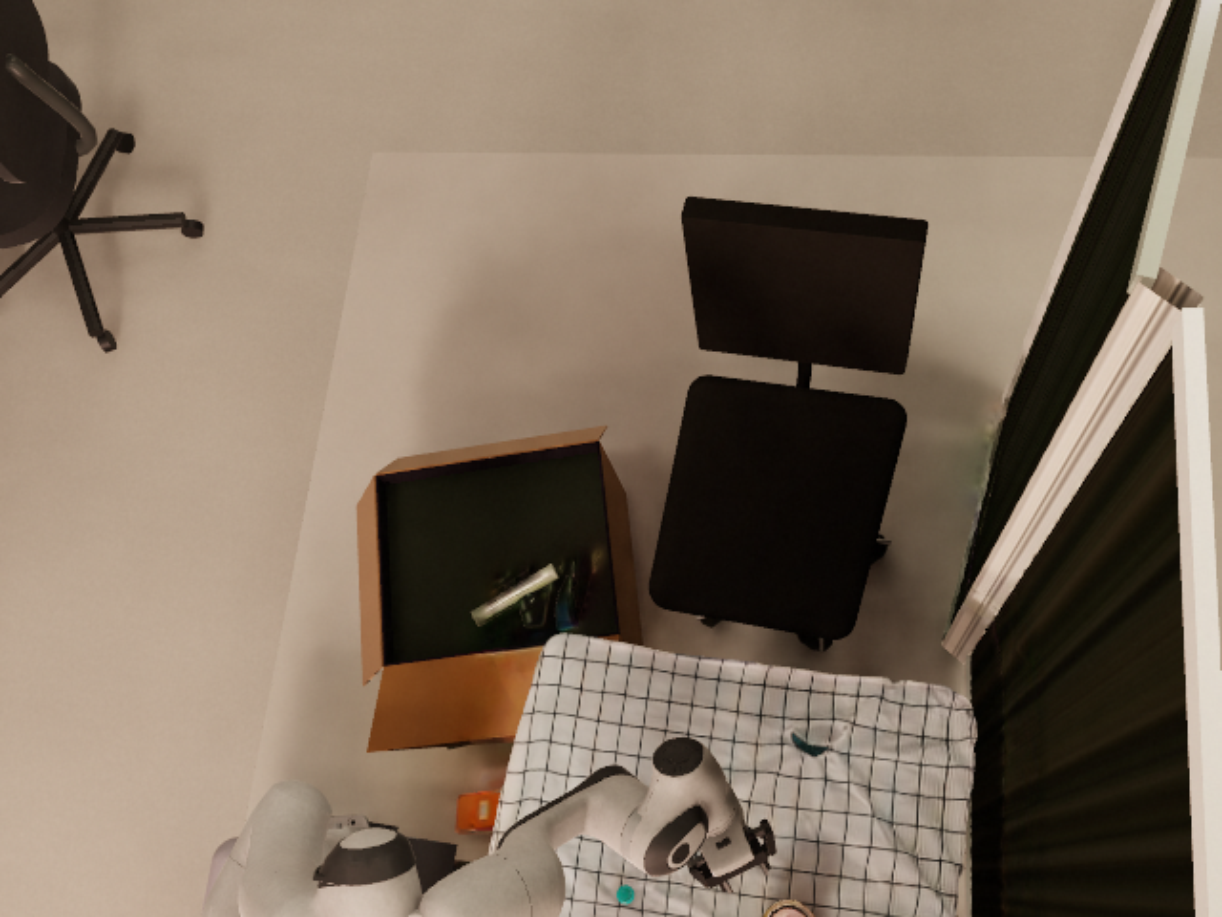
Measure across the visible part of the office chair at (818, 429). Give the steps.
Real span ≈ 42.2 cm
Opposite edges: (681, 416), (903, 438)
Apparent span = √((903 - 681)² + (438 - 416)²) = 223 px
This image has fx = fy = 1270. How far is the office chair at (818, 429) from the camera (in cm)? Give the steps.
Depth = focal length · real span / apparent span = 1270 · 42.2 / 223 = 240.3 cm
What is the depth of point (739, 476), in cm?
241.3
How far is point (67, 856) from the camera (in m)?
2.85
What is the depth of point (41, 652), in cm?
302.8
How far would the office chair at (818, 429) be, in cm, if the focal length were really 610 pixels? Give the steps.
Depth = focal length · real span / apparent span = 610 · 42.2 / 223 = 115.4 cm
